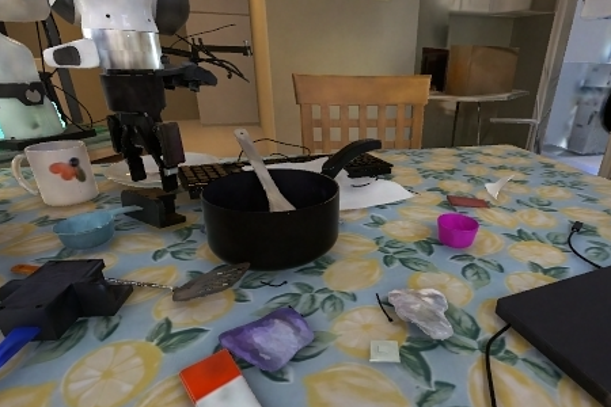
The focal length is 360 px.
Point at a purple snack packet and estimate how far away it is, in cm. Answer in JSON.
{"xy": [255, 339], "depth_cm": 33.2}
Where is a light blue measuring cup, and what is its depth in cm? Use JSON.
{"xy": [86, 227], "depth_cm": 52.4}
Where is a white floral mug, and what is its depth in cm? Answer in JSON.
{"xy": [60, 179], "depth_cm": 60.7}
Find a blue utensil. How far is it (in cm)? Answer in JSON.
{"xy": [49, 303], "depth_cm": 32.1}
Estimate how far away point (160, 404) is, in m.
0.280
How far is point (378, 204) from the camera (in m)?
0.638
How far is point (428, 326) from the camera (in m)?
0.341
